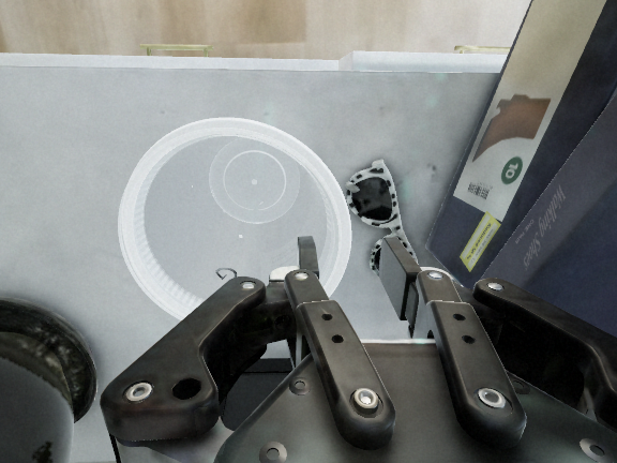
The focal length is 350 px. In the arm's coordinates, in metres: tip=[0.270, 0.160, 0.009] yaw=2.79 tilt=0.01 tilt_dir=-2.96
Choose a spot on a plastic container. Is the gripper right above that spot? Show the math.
Plastic container: at (141, 285)
Spot straight below the gripper: (343, 246)
Offset right in the picture ≈ -0.108 m
Offset up in the picture ≈ -0.027 m
Picture right, in the arm's axes = (cos(yaw), sin(yaw)) = (cos(2.79), sin(2.79)) = (-0.939, 0.344)
Picture up, in the arm's axes = (-sin(yaw), cos(yaw)) = (-0.344, -0.939)
Move = offset right × picture right + offset up × picture up = -0.108 × (-0.939, 0.344) + (-0.027) × (-0.344, -0.939) = (0.111, -0.012) m
Goal = tip + move = (0.270, 0.160) + (0.111, -0.012) = (0.381, 0.148) m
Distance to move = √(0.111² + (-0.012)²) = 0.112 m
Lined up (within 0.02 m)? 0.112 ≥ 0.02, so no
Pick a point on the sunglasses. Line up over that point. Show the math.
Sunglasses: at (369, 189)
Spot straight below the gripper: (343, 246)
Offset right in the picture ≈ 0.042 m
Offset up in the picture ≈ -0.005 m (measured parallel to the ground, though from here the point appears above the landing spot)
Picture right, in the arm's axes = (cos(yaw), sin(yaw)) = (cos(2.79), sin(2.79)) = (-0.939, 0.344)
Picture up, in the arm's axes = (-sin(yaw), cos(yaw)) = (-0.344, -0.939)
Move = offset right × picture right + offset up × picture up = 0.042 × (-0.939, 0.344) + (-0.005) × (-0.344, -0.939) = (-0.038, 0.019) m
Goal = tip + move = (0.270, 0.160) + (-0.038, 0.019) = (0.232, 0.179) m
Distance to move = √((-0.038)² + 0.019²) = 0.042 m
Already lined up (within 0.02 m)? 0.042 ≥ 0.02, so no
